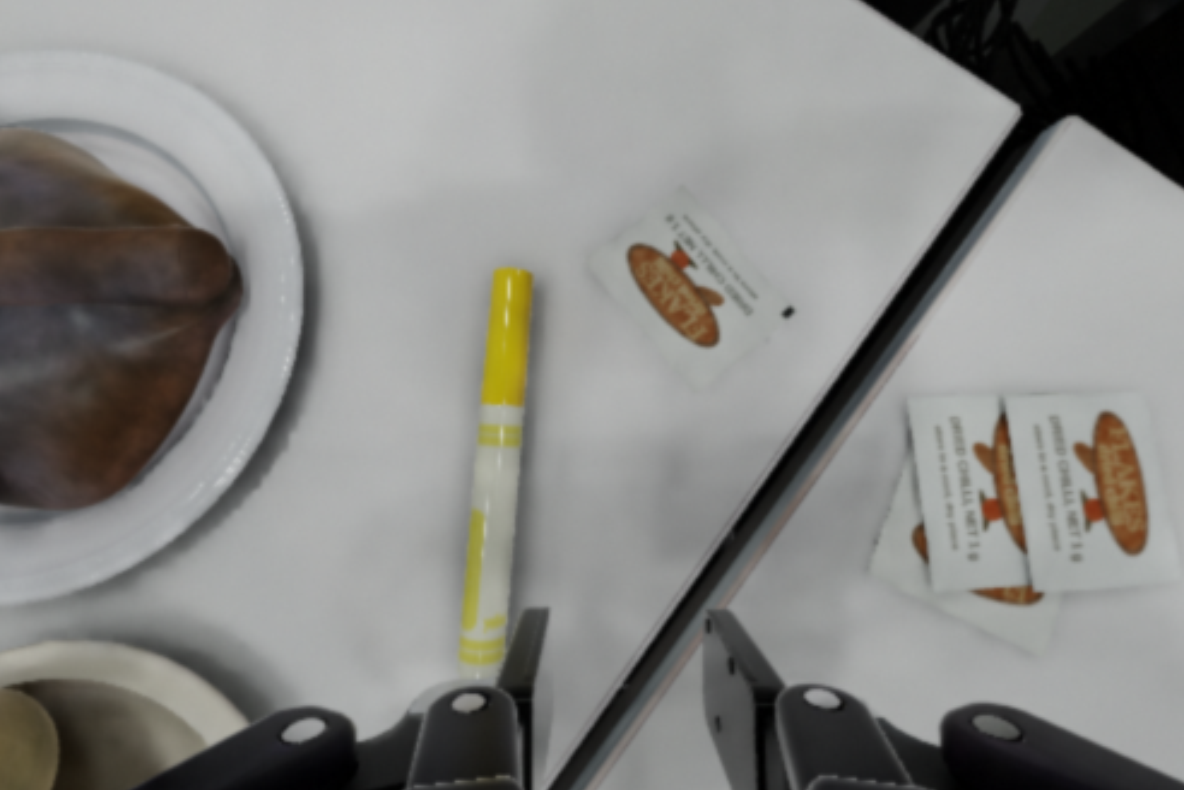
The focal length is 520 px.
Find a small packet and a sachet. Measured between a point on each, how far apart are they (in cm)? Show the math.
Small packet: at (1105, 485), depth ≈ 17.4 cm
Sachet: at (956, 432), depth ≈ 17.8 cm
Difference in the image plane ≈ 5.0 cm
Depth difference = 17.8 − 17.4 = 0.4 cm
Distance = √(difference in the image plane² + depth difference²) = √(5.0² + 0.4²) = 5.0 cm
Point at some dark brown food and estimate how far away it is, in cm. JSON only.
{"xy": [6, 302], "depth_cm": 14.7}
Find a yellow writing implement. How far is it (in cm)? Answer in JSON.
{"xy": [482, 572], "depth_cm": 16.2}
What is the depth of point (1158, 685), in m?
0.173
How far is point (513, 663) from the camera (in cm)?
8.4
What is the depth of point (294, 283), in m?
0.175
